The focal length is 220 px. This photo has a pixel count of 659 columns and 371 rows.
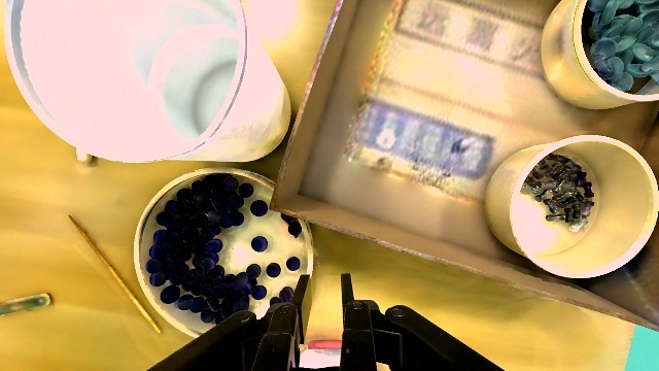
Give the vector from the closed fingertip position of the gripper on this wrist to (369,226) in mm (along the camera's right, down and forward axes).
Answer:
(38, -34, 48)

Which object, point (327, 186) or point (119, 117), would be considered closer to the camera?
point (119, 117)

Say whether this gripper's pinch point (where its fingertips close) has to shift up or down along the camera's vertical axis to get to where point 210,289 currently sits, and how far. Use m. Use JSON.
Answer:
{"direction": "down", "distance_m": 0.041}

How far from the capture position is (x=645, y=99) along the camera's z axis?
0.609 feet

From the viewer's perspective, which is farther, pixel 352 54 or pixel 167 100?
pixel 352 54

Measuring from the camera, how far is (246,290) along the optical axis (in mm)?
241

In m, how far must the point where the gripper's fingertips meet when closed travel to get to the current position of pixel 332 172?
0.116

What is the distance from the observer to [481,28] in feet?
0.716

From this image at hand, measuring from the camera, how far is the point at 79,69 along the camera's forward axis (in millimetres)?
133

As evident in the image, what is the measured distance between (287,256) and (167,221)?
135 mm

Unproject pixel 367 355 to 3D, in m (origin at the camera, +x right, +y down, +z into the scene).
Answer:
(0.012, 0.056, 0.074)

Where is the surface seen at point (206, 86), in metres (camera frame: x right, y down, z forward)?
(-0.130, -0.105, 0.237)

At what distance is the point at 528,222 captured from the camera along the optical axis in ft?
0.763

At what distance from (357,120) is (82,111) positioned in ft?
0.654

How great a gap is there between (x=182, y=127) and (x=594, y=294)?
43.3cm

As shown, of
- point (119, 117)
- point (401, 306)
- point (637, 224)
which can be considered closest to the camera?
point (401, 306)

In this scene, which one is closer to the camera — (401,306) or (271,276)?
(401,306)

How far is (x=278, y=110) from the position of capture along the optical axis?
18.3 cm

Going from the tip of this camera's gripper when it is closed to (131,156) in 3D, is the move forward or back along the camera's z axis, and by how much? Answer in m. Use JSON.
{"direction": "back", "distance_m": 0.046}

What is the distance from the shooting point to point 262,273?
9.91 inches

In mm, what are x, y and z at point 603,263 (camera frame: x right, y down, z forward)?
(241, 68, 197)

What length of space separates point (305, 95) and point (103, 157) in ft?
0.392

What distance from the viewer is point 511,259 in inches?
9.35

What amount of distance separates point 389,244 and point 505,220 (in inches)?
4.59

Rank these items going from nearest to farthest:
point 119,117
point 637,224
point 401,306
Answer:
point 401,306
point 119,117
point 637,224

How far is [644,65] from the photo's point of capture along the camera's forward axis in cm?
19.8

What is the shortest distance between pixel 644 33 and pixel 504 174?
0.543 ft
